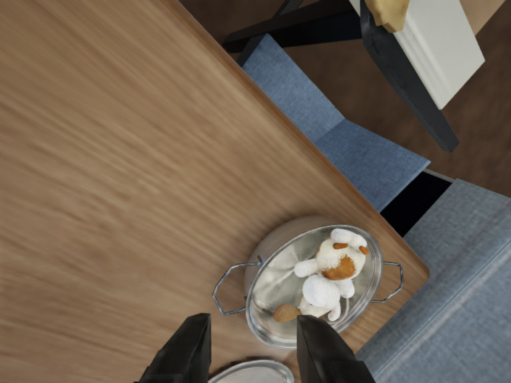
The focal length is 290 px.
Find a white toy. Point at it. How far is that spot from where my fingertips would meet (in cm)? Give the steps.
Where the fingertips would meet: at (254, 337), depth ≈ 13.8 cm
White toy: at (346, 264), depth ≈ 19.5 cm
Forward = object depth - fingertip depth = 19.5 - 13.8 = 5.7 cm
Right of the fingertips ≈ 6.1 cm
Down from the fingertips ≈ -2.0 cm
Total distance = √(forward² + right² + down²) = √(5.7² + 6.1² + (-2.0)²) = 8.6 cm
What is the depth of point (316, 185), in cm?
19.8
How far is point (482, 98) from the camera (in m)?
1.128
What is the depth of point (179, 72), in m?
0.146
